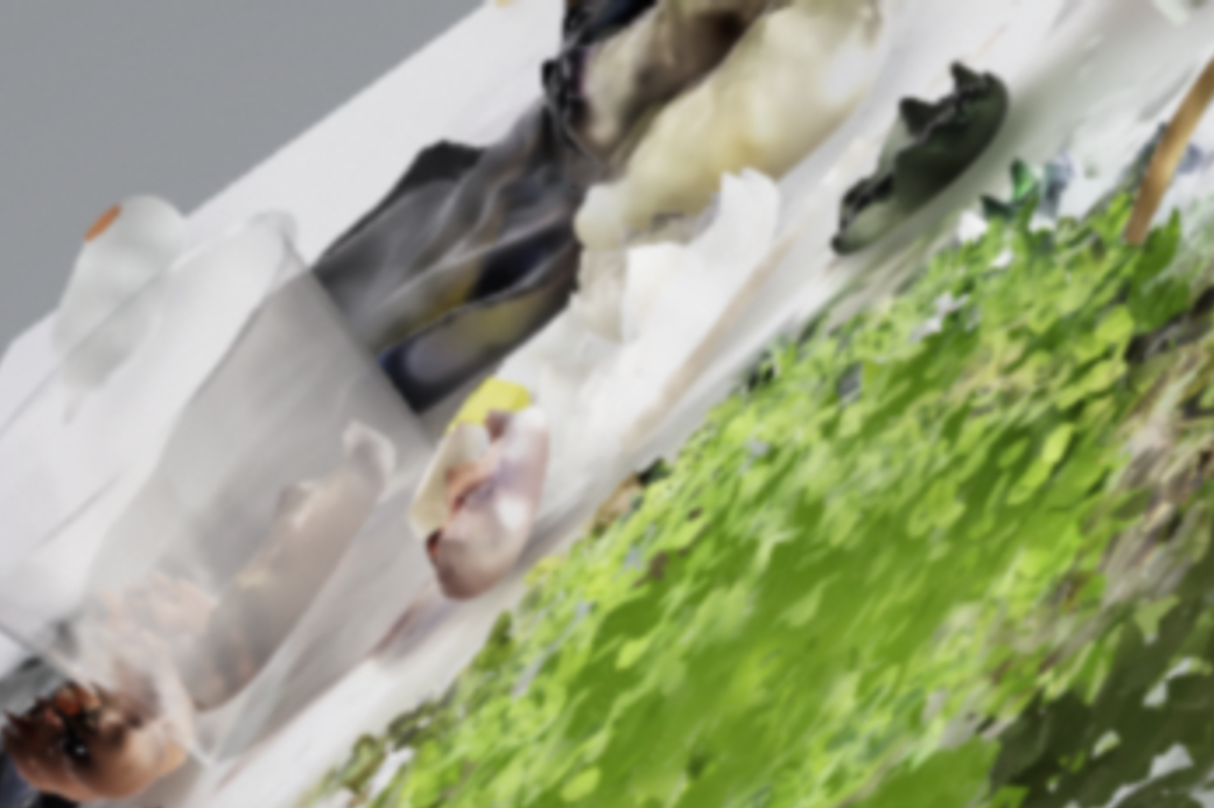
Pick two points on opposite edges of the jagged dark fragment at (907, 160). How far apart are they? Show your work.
Physical size ≈ 4.9 cm
Edge pixels: (832, 236), (994, 74)
Size in the image = √((994 - 832)² + (236 - 74)²) = 229 px
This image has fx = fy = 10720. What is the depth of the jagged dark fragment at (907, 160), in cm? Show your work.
Distance = focal length × physical size / size in the image = 10720 × 4.9 / 229 = 229.4 cm
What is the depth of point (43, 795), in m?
2.421
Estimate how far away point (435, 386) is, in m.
2.424
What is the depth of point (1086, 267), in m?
1.999
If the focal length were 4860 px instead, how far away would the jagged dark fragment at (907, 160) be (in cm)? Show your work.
Distance = focal length × physical size / size in the image = 4860 × 4.9 / 229 = 104.0 cm
